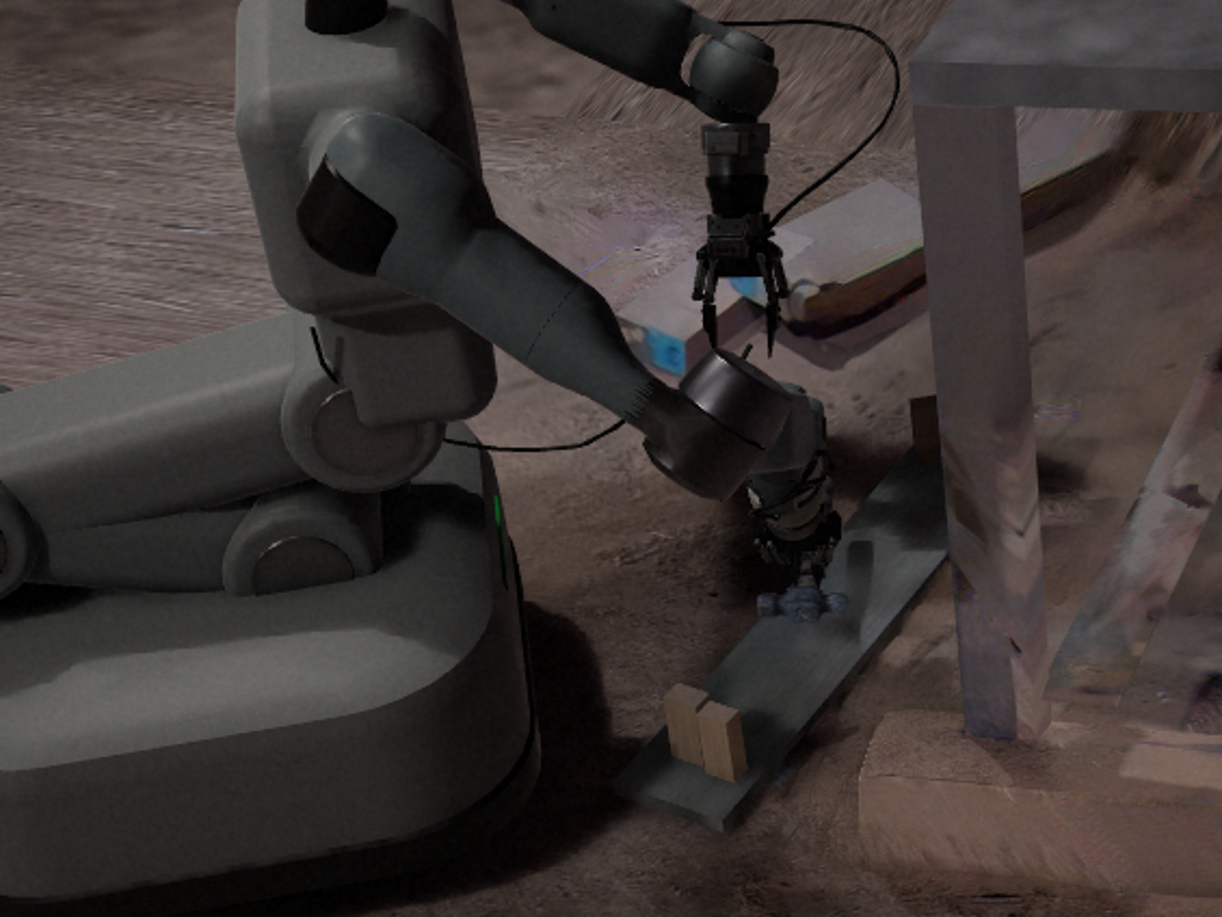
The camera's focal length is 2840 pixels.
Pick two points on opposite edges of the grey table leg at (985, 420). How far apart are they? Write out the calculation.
Real span ≈ 8.7 cm
Endpoints: (939, 423), (1033, 418)
Span in the image = √((1033 − 939)² + (423 − 418)²) = 94 px
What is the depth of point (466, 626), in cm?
271.3
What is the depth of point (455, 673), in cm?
267.5
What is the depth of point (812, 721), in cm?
294.7
